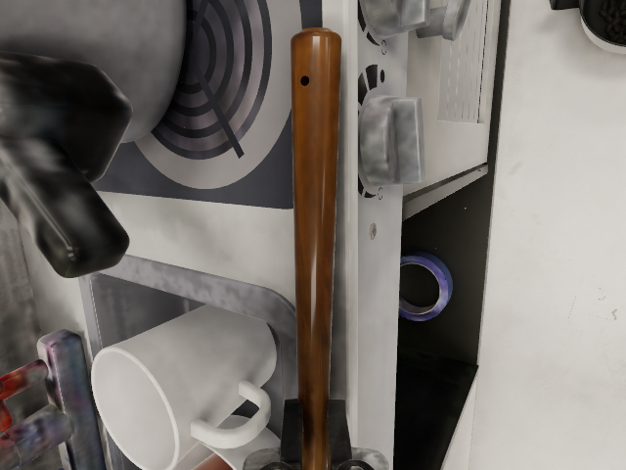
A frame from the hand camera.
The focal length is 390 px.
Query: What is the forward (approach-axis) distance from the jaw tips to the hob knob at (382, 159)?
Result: Approximately 3.3 cm
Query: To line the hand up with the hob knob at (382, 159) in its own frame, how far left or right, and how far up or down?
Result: Right: 3.1 cm / up: 10.5 cm
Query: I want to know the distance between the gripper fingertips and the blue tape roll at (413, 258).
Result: Approximately 44.4 cm
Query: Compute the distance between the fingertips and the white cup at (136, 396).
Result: Approximately 13.6 cm
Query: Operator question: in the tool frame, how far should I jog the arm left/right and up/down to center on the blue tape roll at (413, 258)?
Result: Right: 14.6 cm / down: 2.4 cm
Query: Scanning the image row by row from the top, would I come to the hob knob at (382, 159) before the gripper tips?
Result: Yes
